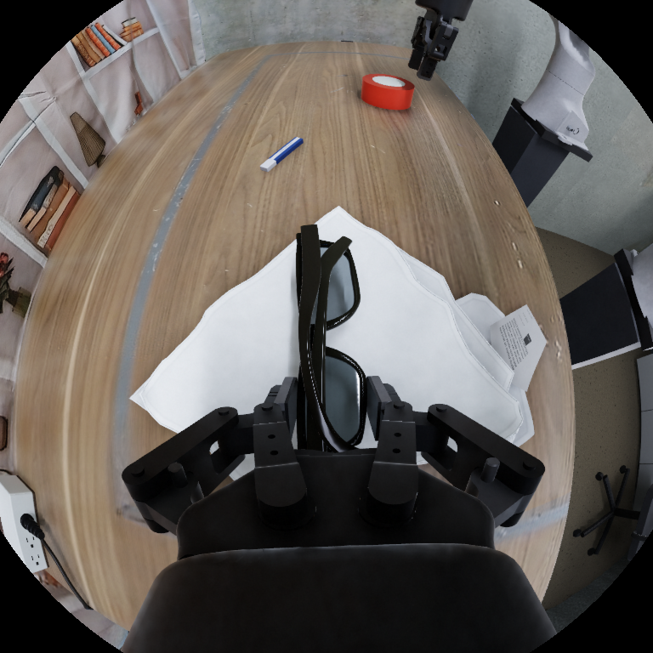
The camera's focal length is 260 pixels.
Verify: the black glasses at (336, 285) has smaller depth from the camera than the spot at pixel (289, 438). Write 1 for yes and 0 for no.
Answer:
0
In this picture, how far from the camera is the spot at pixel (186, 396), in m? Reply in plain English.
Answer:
The spot at pixel (186, 396) appears at a camera distance of 0.181 meters.
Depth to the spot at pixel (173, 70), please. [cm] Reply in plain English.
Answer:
Relative to the camera, the spot at pixel (173, 70) sits at a depth of 41.8 centimeters.
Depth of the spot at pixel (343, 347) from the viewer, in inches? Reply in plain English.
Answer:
The depth of the spot at pixel (343, 347) is 7.6 inches.
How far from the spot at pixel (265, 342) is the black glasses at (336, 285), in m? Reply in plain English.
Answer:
The 3D distance between the black glasses at (336, 285) and the spot at pixel (265, 342) comes to 0.067 meters.
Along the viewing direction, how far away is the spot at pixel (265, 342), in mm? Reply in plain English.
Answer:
From the viewpoint of this photo, the spot at pixel (265, 342) is 192 millimeters away.
